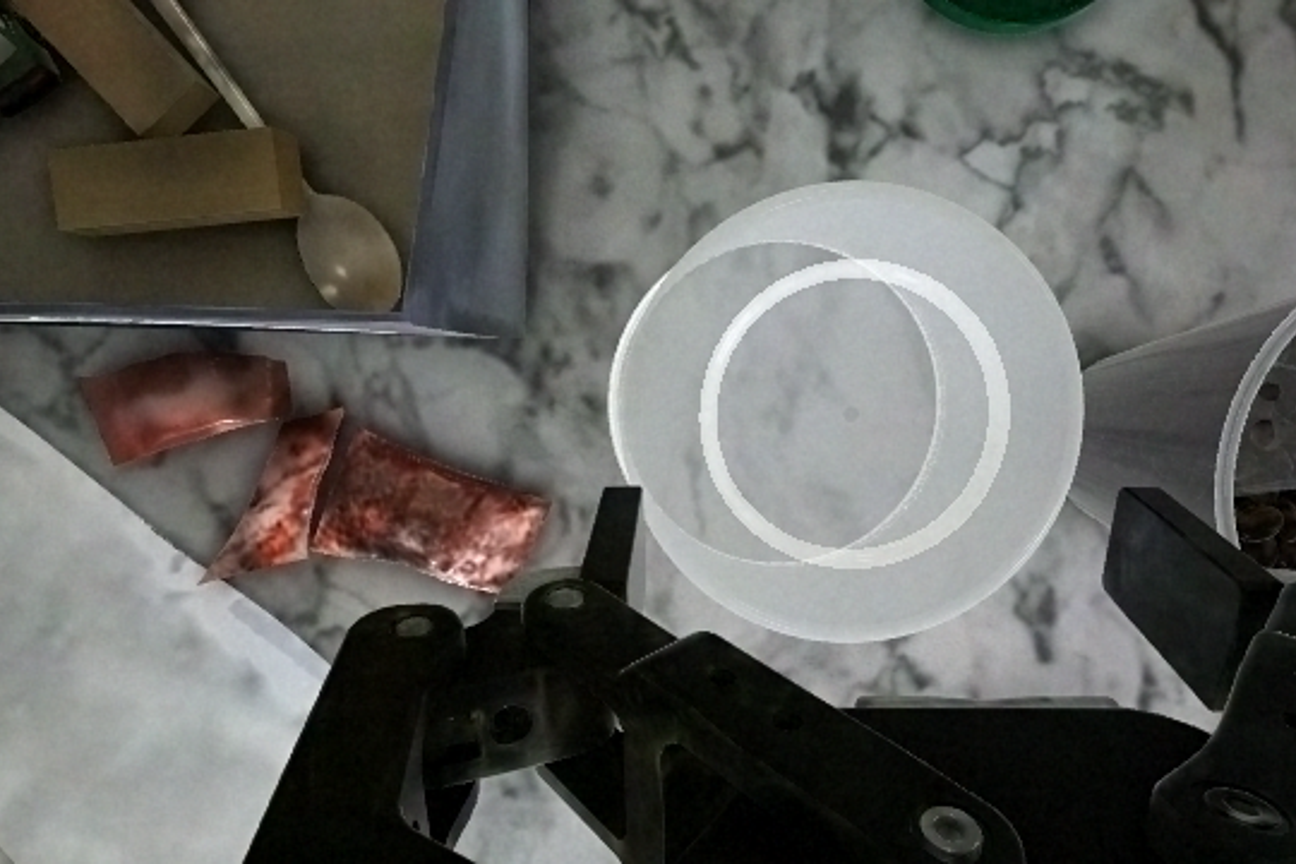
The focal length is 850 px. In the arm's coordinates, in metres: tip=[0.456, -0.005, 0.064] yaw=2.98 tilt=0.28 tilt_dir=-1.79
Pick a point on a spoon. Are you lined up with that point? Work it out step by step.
Spoon: pixel (358, 250)
Where the gripper would land: (785, 453)
Offset right in the picture ~ -0.143 m
Offset up in the picture ~ 0.069 m
Picture right, in the arm's axes = (cos(yaw), sin(yaw)) = (cos(2.98), sin(2.98)) = (-0.987, 0.161)
Picture up, in the arm's axes = (-sin(yaw), cos(yaw)) = (-0.161, -0.987)
Move = offset right * picture right + offset up * picture up = -0.143 * (-0.987, 0.161) + 0.069 * (-0.161, -0.987) = (0.130, -0.091) m
Target = tip + move = (0.456, -0.005) + (0.130, -0.091) = (0.586, -0.096) m
Distance to move = sqrt(0.130**2 + (-0.091)**2) = 0.159 m
Lined up (within 0.02 m)? 0.159 >= 0.02, so no
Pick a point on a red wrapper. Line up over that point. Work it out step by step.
Red wrapper: pixel (459, 529)
Where the gripper would land: (785, 453)
Offset right in the picture ~ -0.110 m
Offset up in the picture ~ -0.024 m
Picture right, in the arm's axes = (cos(yaw), sin(yaw)) = (cos(2.98), sin(2.98)) = (-0.987, 0.161)
Picture up, in the arm's axes = (-sin(yaw), cos(yaw)) = (-0.161, -0.987)
Move = offset right * picture right + offset up * picture up = -0.110 * (-0.987, 0.161) + (-0.024) * (-0.161, -0.987) = (0.112, 0.006) m
Target = tip + move = (0.456, -0.005) + (0.112, 0.006) = (0.568, 0.001) m
Distance to move = sqrt(0.112**2 + 0.006**2) = 0.112 m
Lined up before the move (within 0.02 m)? 0.112 >= 0.02, so no
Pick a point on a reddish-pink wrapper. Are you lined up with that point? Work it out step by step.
Reddish-pink wrapper: pixel (133, 416)
Where the gripper would land: (785, 453)
Offset right in the picture ~ -0.219 m
Offset up in the picture ~ 0.014 m
Picture right, in the arm's axes = (cos(yaw), sin(yaw)) = (cos(2.98), sin(2.98)) = (-0.987, 0.161)
Picture up, in the arm's axes = (-sin(yaw), cos(yaw)) = (-0.161, -0.987)
Move = offset right * picture right + offset up * picture up = -0.219 * (-0.987, 0.161) + 0.014 * (-0.161, -0.987) = (0.214, -0.049) m
Target = tip + move = (0.456, -0.005) + (0.214, -0.049) = (0.670, -0.054) m
Distance to move = sqrt(0.214**2 + (-0.049)**2) = 0.220 m
Lined up (within 0.02 m)? 0.220 >= 0.02, so no
